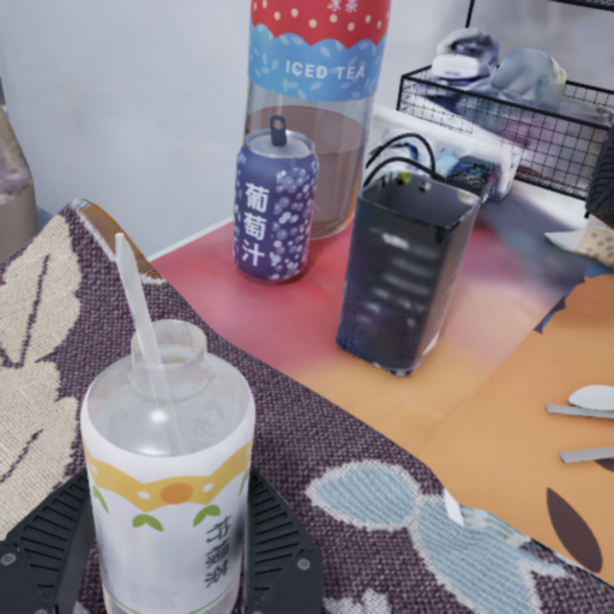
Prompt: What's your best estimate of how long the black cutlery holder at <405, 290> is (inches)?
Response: 5.4in

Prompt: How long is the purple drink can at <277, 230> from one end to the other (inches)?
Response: 5.2in

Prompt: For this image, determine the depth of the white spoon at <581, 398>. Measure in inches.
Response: 17.9in

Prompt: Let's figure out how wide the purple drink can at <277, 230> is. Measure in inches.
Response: 2.4in

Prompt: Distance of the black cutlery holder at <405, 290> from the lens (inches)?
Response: 16.4in

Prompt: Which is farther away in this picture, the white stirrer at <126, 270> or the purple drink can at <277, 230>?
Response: the purple drink can

